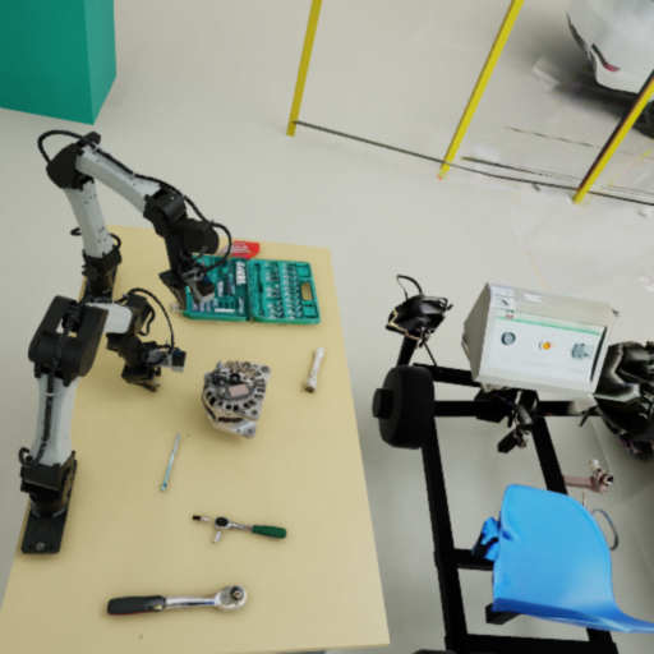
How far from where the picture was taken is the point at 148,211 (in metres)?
1.266

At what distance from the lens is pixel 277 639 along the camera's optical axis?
3.699ft

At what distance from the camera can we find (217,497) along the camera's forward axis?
128.8cm

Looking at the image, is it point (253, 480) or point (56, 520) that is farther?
point (253, 480)

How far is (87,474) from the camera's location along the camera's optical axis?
1.255 m

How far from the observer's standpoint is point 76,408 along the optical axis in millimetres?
1352

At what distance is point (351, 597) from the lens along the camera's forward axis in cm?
121.2

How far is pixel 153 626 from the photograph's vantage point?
109.3 cm

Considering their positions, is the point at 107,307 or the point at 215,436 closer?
the point at 107,307

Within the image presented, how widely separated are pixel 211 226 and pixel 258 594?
0.785 metres

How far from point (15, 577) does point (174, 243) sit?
74.1 cm

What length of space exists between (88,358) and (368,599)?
0.753m

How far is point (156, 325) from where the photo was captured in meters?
1.567

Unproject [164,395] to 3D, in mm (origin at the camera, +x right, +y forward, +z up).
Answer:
(-403, 1428, -169)

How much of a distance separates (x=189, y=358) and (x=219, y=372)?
0.772 ft

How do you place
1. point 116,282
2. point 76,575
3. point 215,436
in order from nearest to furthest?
point 76,575
point 215,436
point 116,282

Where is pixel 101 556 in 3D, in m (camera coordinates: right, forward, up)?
(-0.451, 1.154, -0.458)
